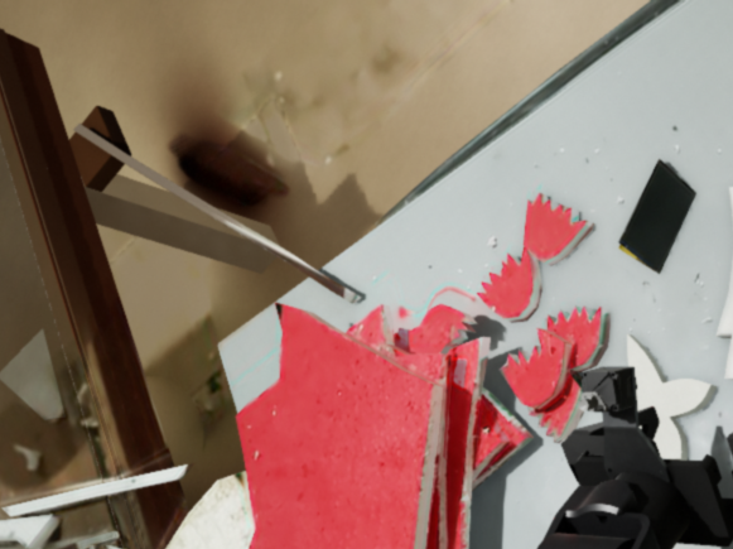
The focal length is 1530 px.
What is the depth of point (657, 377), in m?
1.163
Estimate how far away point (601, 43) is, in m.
1.248
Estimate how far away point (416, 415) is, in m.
1.203
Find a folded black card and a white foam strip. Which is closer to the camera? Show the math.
Folded black card: pixel (649, 220), depth: about 118.6 cm
White foam strip: pixel (211, 531), depth: about 136.3 cm
Comparison: 118.6 < 136.3
Closer to the camera: folded black card
